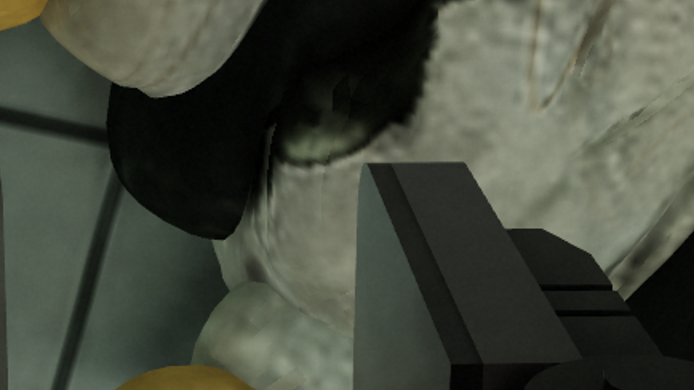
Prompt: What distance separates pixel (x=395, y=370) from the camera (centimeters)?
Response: Around 10.5 cm.

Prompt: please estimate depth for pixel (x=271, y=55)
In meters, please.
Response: 0.206 m or so.

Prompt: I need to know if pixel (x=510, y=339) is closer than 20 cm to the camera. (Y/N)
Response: Y

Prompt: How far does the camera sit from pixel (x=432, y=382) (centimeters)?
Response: 9.2 cm, roughly.

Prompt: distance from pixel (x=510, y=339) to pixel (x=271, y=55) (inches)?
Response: 4.7 in or so.

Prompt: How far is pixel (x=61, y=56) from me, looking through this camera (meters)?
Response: Approximately 0.244 m.

